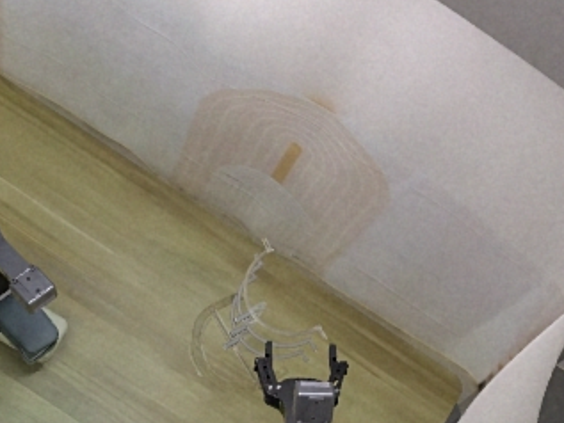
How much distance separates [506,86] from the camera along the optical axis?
4.406ft

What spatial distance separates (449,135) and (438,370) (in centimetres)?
60.1

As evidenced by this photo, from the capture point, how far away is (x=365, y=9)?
1363 millimetres

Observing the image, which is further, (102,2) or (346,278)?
(346,278)

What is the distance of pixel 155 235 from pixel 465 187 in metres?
0.584

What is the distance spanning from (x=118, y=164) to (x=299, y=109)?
0.488 meters

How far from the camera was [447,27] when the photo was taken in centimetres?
132.3

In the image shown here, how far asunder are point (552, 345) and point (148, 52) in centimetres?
68.3

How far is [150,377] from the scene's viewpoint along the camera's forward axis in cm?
190.9

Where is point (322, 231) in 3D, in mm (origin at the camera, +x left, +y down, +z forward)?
(-56, 28, 1867)

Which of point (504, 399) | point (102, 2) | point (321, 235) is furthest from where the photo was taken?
point (321, 235)

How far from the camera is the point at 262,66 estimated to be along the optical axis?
5.033 ft

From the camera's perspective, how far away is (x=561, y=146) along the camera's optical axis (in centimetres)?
136.6

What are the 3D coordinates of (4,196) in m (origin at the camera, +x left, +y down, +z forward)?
(0.399, -0.022, 1.964)

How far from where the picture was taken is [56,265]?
76.45 inches

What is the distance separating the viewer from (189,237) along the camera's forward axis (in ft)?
6.542

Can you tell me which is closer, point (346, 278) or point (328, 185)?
point (328, 185)
